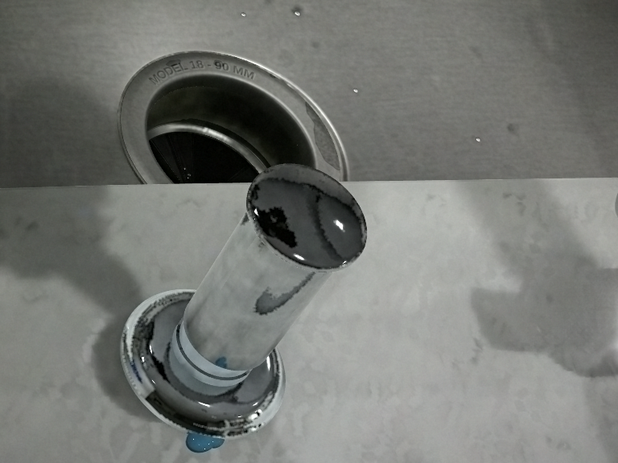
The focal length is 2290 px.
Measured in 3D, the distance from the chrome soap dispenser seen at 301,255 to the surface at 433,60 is 58.6 centimeters.
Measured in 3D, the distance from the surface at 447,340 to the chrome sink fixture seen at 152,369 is 11.5 centimeters.
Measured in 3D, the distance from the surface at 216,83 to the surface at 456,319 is 41.7 centimeters.
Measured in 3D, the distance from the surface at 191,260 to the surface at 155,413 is 6.4 centimeters.
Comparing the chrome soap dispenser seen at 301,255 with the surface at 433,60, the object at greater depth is the surface at 433,60.
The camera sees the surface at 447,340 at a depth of 76.3 centimeters.
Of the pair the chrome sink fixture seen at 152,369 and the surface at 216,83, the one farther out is the surface at 216,83.
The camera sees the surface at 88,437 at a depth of 68.1 centimeters.
